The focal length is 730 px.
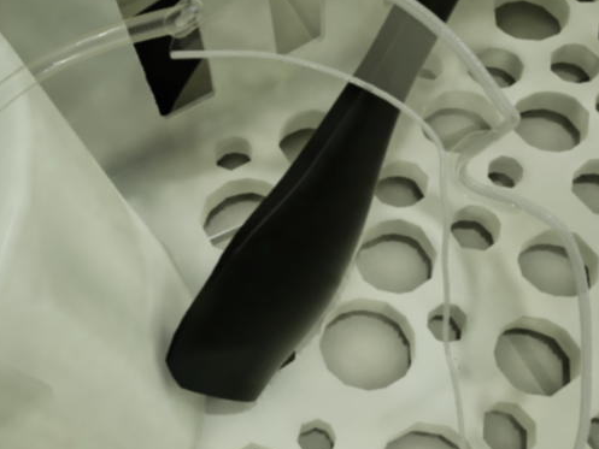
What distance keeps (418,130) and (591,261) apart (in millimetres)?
61

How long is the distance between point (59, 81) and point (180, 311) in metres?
0.066

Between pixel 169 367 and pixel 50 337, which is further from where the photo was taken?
pixel 169 367

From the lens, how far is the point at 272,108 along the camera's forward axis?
227mm

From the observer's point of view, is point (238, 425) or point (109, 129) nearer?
point (238, 425)

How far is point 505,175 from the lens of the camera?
0.227 m

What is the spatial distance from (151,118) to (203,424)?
8.7 cm

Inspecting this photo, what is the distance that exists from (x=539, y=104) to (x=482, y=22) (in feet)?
0.112

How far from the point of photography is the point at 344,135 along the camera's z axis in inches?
6.16

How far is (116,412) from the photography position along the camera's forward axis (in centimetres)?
13.6

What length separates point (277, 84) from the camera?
0.229 meters

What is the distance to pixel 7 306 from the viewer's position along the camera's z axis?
10.0cm

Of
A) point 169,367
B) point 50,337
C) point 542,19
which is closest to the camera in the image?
point 50,337

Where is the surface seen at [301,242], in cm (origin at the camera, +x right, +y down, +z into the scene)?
(0.0, 0.4, 15.5)

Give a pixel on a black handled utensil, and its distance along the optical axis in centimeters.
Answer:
(316, 230), 15.7 centimeters

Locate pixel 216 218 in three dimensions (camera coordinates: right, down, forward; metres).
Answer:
(-0.026, -0.002, 0.224)

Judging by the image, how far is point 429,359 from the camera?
0.186 meters

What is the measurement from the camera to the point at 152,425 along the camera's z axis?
15.1cm
